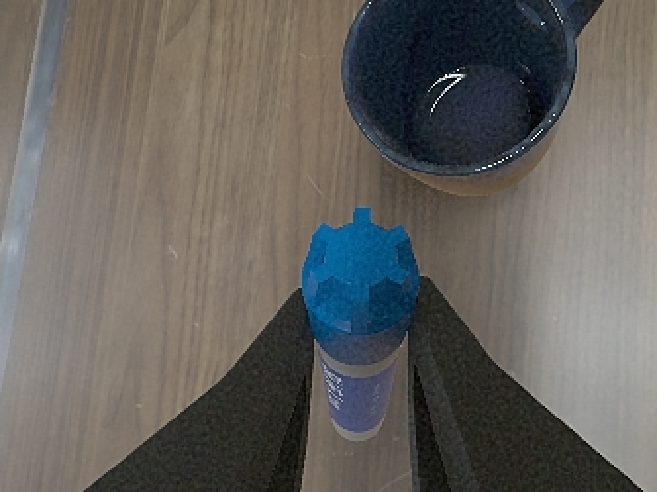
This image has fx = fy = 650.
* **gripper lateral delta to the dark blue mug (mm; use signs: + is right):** +38
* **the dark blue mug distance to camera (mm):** 323
